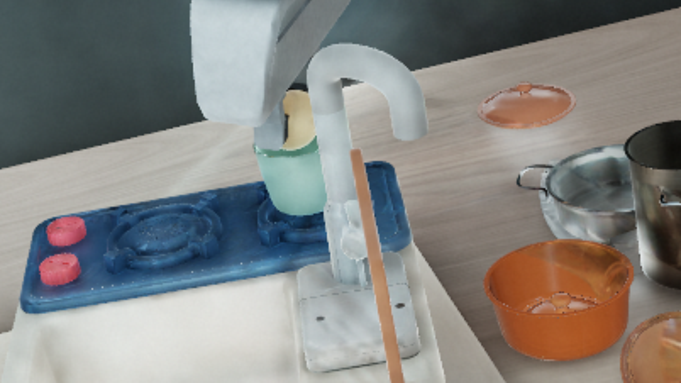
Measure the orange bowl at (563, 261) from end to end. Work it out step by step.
Actual size ≈ 8.5 cm
Endpoints: (489, 299), (628, 299)
Size in the image = 628 - 489 = 139 px
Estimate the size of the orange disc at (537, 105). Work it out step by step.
Actual size ≈ 8.2 cm
Endpoints: (477, 105), (575, 105)
Size in the image = 575 - 477 = 98 px
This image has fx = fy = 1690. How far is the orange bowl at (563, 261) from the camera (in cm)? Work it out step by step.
Depth = focal length * actual size / size in the image = 1690 * 8.5 / 139 = 103.3 cm
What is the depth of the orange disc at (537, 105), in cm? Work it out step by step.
Depth = focal length * actual size / size in the image = 1690 * 8.2 / 98 = 141.4 cm
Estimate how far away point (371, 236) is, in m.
0.716
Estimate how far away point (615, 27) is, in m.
1.519
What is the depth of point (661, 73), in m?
1.412
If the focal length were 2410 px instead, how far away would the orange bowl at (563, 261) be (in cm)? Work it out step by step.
Depth = focal length * actual size / size in the image = 2410 * 8.5 / 139 = 147.4 cm
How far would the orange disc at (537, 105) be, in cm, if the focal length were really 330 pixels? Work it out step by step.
Depth = focal length * actual size / size in the image = 330 * 8.2 / 98 = 27.6 cm
